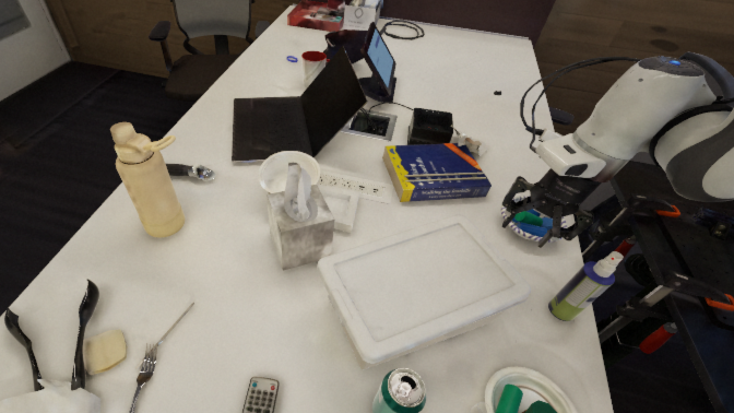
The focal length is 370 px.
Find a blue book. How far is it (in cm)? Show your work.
Position in the image: (448, 154)
Edge pixels: (388, 174), (482, 170)
Size in pixels = √((482 − 388)² + (174 − 170)²) = 94 px
Physical size ≈ 25.1 cm
Depth = focal length × physical size ÷ size in pixels = 370 × 25.1 ÷ 94 = 98.8 cm
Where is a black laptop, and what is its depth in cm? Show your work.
Position in the image: (341, 84)
Edge pixels: (231, 148), (361, 85)
Size in pixels = √((361 − 231)² + (148 − 85)²) = 144 px
Physical size ≈ 40.8 cm
Depth = focal length × physical size ÷ size in pixels = 370 × 40.8 ÷ 144 = 104.8 cm
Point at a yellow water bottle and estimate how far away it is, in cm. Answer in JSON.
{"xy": [169, 215], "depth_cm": 82.3}
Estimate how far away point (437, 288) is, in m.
0.640
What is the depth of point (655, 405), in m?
1.364
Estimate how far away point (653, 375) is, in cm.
144.2
